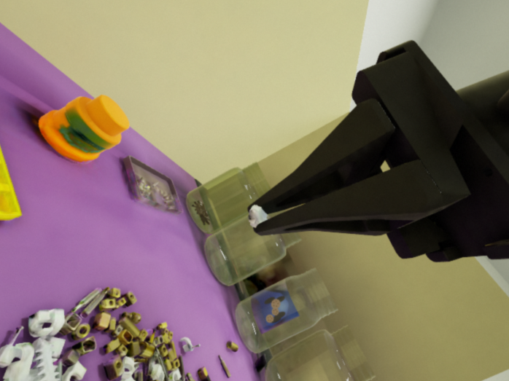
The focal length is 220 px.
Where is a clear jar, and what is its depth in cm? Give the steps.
Location: (227, 261)
Edge pixels: (238, 220), (263, 268)
Span in the image = √((263 − 238)² + (268 − 220)²) = 54 px
Actual span ≈ 9.8 cm
Distance = focal length × actual span / span in the image = 220 × 9.8 / 54 = 39.9 cm
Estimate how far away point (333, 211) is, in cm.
9.8
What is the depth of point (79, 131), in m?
0.206
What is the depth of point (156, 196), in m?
0.341
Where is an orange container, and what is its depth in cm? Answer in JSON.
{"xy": [93, 130], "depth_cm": 20.9}
